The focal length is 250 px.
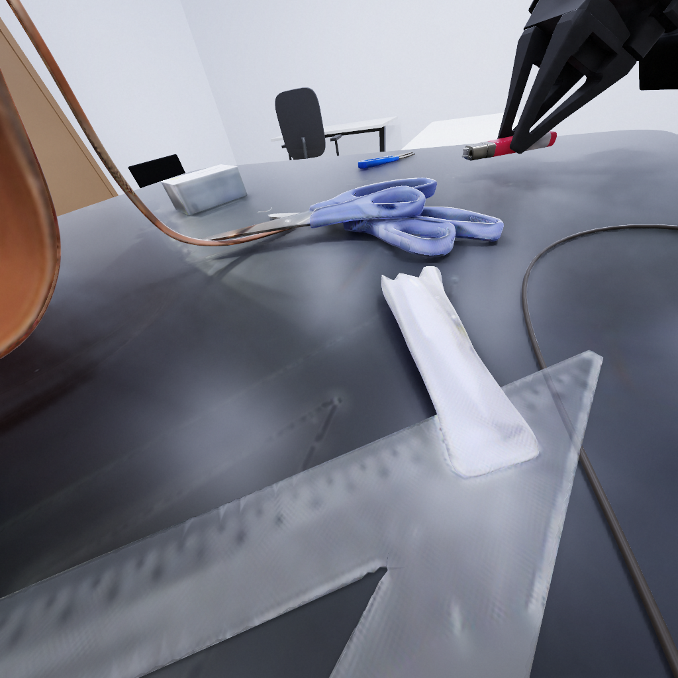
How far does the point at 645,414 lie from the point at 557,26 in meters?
0.287

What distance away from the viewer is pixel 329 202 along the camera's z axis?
19.5 centimetres

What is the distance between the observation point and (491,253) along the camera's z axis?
0.150 meters

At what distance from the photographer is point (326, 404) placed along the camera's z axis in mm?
91

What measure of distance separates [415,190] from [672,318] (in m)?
0.146

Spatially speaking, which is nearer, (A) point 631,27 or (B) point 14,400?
(B) point 14,400

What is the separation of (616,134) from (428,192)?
33.6cm

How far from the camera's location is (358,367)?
0.332 feet

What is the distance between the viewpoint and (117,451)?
0.290 ft

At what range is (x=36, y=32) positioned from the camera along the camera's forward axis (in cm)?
10.2

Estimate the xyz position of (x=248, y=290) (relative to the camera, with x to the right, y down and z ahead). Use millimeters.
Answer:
(-57, -30, 157)

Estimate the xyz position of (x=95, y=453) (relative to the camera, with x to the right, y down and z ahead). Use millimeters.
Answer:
(-87, 41, 89)

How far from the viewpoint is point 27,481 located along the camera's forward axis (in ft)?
0.279

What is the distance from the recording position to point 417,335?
0.093m

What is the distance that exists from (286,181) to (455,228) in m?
0.309

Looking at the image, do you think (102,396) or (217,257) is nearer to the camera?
(102,396)

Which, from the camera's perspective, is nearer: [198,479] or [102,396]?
[198,479]

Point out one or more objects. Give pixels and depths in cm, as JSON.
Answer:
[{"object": "periwinkle blue handled scissors", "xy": [400, 196], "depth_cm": 18.5}, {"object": "red white lighter", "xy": [476, 149], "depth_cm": 24.1}]
